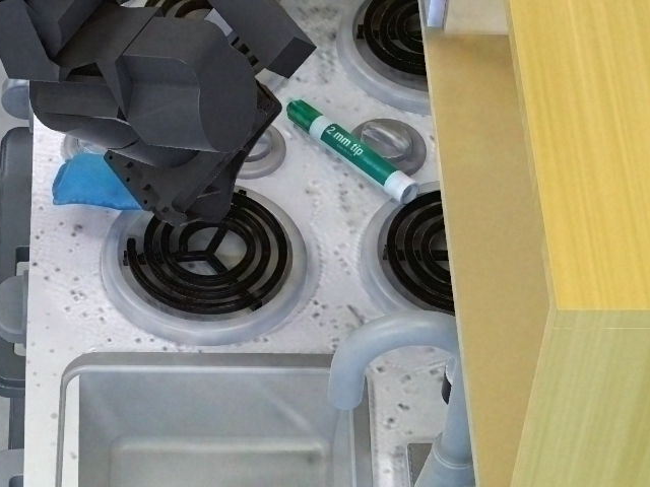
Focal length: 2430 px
**Question:** How far away from the viewer does the spot at 232,289 sit? In m, please. Number only.
**Answer:** 1.53

**Question:** How far away from the viewer does the tap spout seen at 351,365 sit? In m, please. Number only.
**Answer:** 1.31

**Question:** How far away from the viewer does the spot at 36,421 sit? In m, please. Number only.
**Answer:** 1.48

**Question:** How far away from the viewer does the spot at 148,48 sit? In m, please. Number only.
**Answer:** 1.31

**Question:** How far away from the viewer does the spot at 167,407 sit? In m, please. Number only.
**Answer:** 1.53

